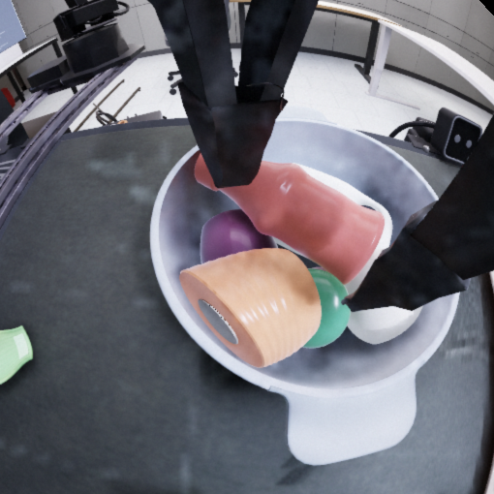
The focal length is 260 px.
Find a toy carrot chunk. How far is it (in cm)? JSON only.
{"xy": [250, 299], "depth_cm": 5.8}
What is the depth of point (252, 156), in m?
0.071
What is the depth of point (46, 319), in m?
0.130
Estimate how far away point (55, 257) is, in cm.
15.1
